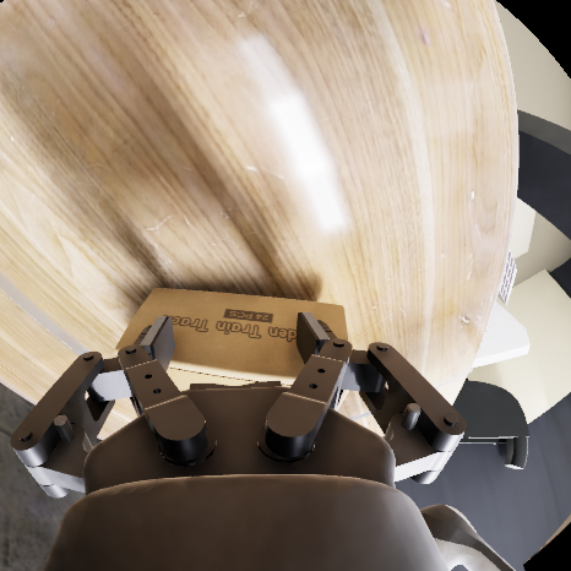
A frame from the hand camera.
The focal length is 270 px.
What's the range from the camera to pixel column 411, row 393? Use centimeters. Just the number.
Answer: 8
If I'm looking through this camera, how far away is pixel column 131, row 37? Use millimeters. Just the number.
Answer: 84
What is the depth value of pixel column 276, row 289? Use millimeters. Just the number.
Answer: 215
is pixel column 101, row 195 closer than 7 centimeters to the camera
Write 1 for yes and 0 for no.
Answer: 0
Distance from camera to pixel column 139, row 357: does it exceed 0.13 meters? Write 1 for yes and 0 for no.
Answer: 0
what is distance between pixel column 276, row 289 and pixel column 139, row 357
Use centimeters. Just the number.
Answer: 13
